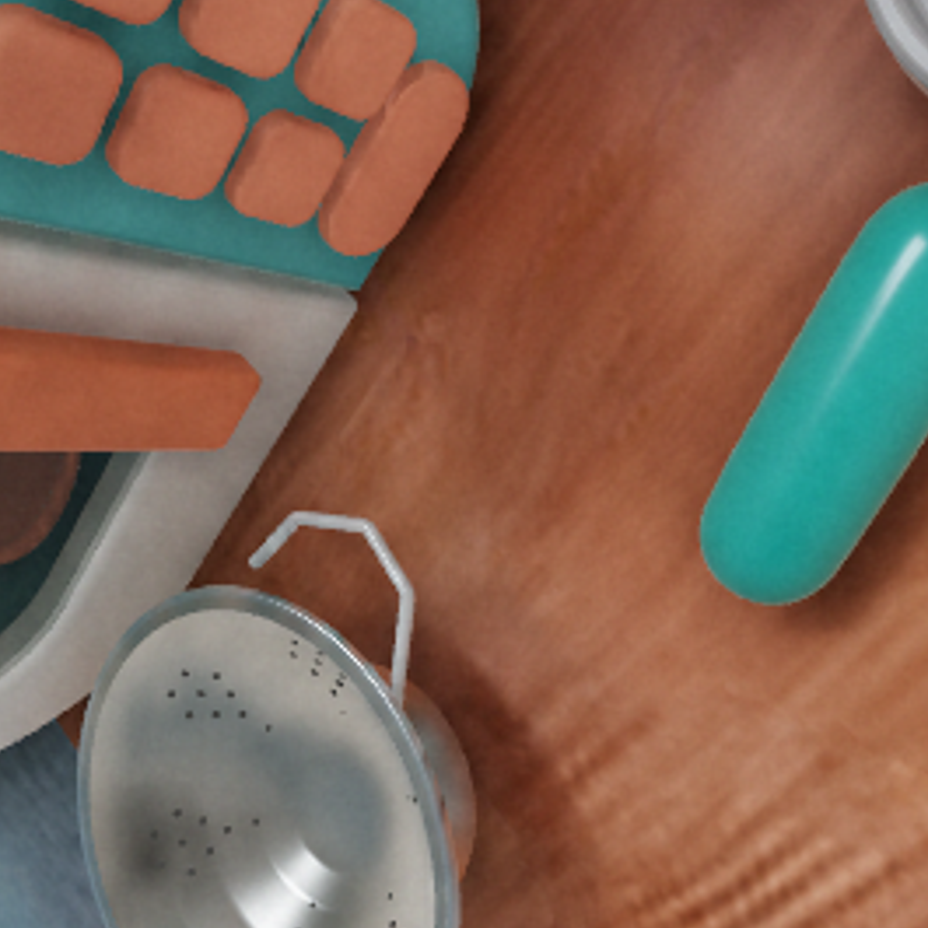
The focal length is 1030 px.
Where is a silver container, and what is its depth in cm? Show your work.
Location: (344, 828)
Endpoints: (84, 864), (468, 769)
Size in the image = sqrt((468 - 84)^2 + (864 - 769)^2) = 396 px
True size ≈ 9.2 cm
Depth = focal length * true size / size in the image = 1030 * 9.2 / 396 = 23.9 cm
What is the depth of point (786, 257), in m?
0.18
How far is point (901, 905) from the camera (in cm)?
18.2
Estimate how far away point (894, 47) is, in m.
0.14
